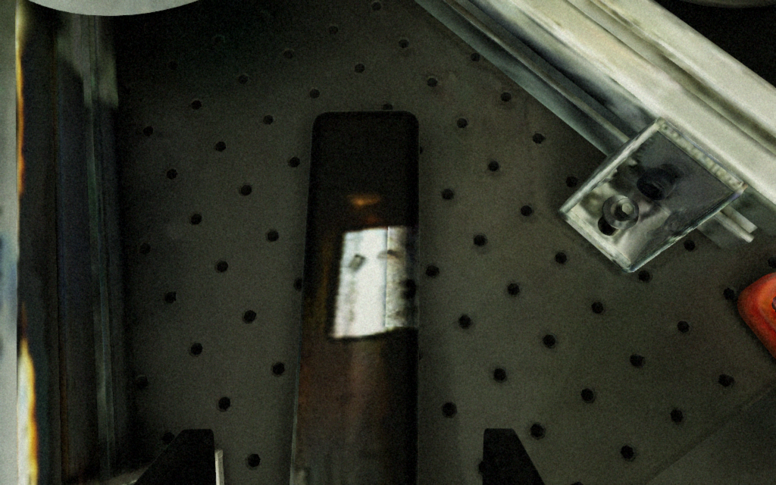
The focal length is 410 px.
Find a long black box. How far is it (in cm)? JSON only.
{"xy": [364, 371], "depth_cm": 14.0}
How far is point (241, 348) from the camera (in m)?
0.169
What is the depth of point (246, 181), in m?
0.185
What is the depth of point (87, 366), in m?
0.142
